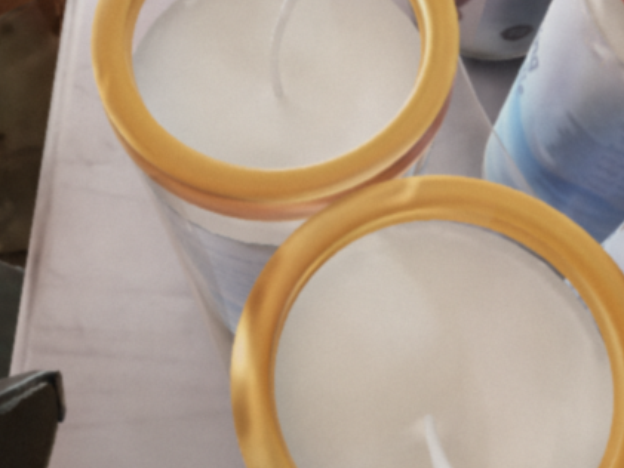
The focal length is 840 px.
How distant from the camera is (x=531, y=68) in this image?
0.751 ft

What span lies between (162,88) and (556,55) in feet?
0.319

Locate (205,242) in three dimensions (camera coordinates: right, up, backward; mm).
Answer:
(-23, -2, -178)

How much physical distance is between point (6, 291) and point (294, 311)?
32.3 cm

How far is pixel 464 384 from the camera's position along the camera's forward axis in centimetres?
15.7

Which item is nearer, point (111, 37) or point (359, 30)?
point (111, 37)

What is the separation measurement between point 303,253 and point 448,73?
0.141 feet

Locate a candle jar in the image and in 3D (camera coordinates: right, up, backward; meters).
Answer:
[503,409], at (0.035, -0.032, -0.155)

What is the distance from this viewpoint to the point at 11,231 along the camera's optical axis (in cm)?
103.1

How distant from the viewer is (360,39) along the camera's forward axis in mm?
184

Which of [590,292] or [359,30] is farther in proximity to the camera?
[359,30]

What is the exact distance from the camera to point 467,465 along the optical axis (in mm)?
152

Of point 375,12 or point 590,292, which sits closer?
point 590,292

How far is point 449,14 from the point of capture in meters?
0.155

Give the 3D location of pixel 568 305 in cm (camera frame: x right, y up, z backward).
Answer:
(4.9, -1.4, -15.9)

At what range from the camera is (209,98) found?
0.591 ft

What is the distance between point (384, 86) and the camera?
0.180m

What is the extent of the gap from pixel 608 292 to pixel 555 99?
0.091 metres
